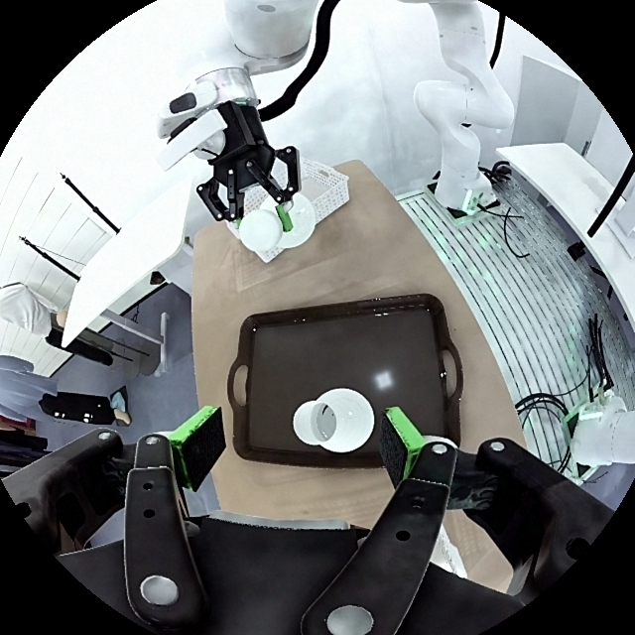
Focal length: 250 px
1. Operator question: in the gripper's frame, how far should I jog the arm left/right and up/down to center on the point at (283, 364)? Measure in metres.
Left 0.057 m / down 0.044 m.
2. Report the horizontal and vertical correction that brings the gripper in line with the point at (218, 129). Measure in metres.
Left 0.072 m / up 0.204 m.
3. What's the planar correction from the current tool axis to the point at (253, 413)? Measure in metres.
Left 0.114 m / down 0.138 m.
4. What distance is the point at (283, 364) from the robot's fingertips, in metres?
0.348 m.
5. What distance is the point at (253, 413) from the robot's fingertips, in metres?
0.365 m.
